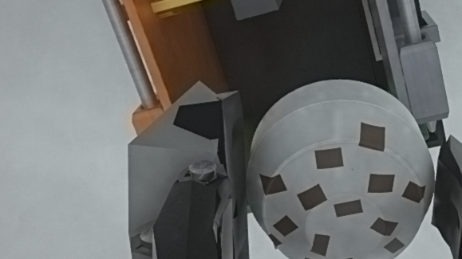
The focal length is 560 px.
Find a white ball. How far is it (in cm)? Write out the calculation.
Position in the image: (345, 196)
Opposite edges: (253, 215), (424, 140)
Size in the image = √((424 - 253)² + (215 - 140)²) = 187 px
Physical size ≈ 4.5 cm
Depth = focal length × physical size / size in the image = 560 × 4.5 / 187 = 13.5 cm
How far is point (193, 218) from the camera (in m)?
0.088
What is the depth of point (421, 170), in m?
0.132
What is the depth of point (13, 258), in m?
0.384
